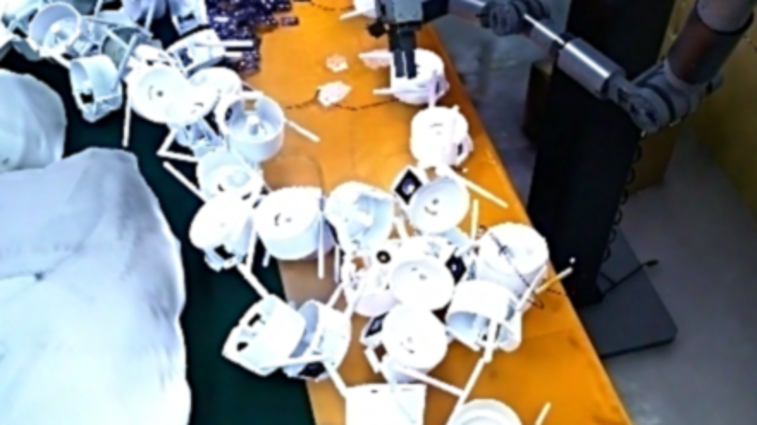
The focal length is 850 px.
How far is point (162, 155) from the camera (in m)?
1.41
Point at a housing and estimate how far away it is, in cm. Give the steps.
Pixel: (240, 140)
Edge pixels: (235, 157), (280, 109)
Size in pixels = sqrt((280 - 235)^2 + (157 - 109)^2) = 66 px
Actual size ≈ 10.8 cm
Depth = focal length * actual size / size in pixels = 850 * 10.8 / 66 = 139.1 cm
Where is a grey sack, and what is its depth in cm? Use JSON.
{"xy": [35, 315], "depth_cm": 108.4}
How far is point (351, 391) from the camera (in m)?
1.07
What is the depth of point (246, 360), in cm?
110.9
